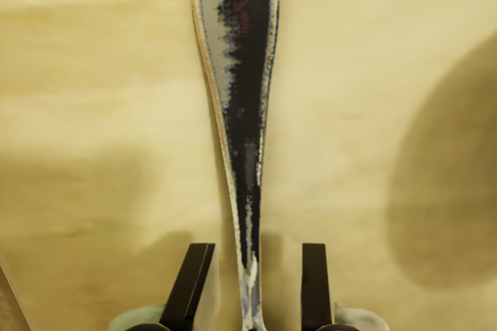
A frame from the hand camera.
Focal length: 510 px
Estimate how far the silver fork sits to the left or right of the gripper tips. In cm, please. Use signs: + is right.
-0.2
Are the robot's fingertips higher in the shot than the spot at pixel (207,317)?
yes
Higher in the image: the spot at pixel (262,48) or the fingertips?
the spot at pixel (262,48)
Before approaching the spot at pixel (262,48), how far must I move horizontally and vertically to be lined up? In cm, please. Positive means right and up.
[0.1, 5.9]
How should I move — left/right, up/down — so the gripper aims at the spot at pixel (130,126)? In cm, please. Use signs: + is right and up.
[-3.8, 3.6]
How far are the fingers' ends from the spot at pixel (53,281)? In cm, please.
8.1
